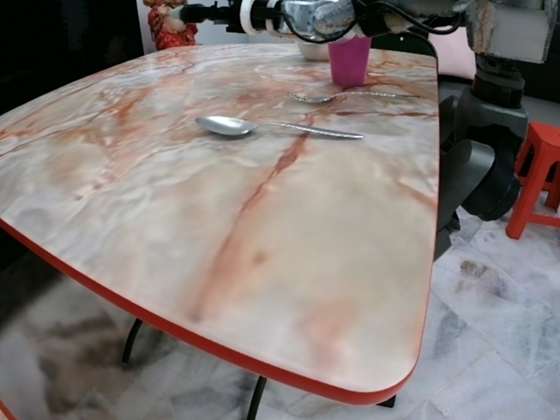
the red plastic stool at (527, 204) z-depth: 1.158 m
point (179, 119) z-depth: 0.426 m
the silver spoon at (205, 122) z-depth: 0.377 m
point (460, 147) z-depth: 0.431 m
